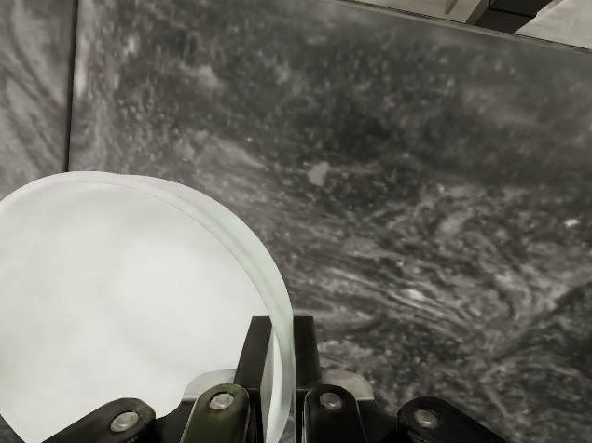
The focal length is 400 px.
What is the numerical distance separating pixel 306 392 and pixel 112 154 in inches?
10.09

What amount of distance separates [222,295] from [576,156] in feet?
0.684

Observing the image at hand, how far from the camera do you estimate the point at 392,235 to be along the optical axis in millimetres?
258

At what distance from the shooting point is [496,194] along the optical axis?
237mm

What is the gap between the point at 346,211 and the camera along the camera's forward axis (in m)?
0.260

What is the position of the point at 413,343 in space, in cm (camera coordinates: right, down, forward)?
(8.1, 8.5, 27.3)

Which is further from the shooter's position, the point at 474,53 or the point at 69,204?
the point at 474,53

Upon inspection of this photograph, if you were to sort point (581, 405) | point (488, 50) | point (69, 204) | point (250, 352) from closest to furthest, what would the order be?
point (250, 352)
point (69, 204)
point (488, 50)
point (581, 405)

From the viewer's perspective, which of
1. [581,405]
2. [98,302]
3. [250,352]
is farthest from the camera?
[581,405]

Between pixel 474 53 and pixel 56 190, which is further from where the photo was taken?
pixel 474 53

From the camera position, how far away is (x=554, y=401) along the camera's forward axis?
0.261 m

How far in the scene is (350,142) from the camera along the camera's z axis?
0.816 ft

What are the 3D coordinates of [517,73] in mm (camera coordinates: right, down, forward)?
(123, -82, 219)

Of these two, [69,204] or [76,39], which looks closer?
[69,204]

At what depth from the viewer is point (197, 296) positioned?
168 mm

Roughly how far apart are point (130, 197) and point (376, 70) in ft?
0.533

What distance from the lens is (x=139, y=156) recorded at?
0.934 feet

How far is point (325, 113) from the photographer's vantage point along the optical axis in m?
0.247

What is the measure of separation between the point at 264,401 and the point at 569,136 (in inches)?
8.71

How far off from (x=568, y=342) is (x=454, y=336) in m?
0.067

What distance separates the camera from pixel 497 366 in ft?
0.865

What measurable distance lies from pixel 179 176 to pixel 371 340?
17.9 cm

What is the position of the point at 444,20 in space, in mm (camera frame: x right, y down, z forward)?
(83, -113, 223)
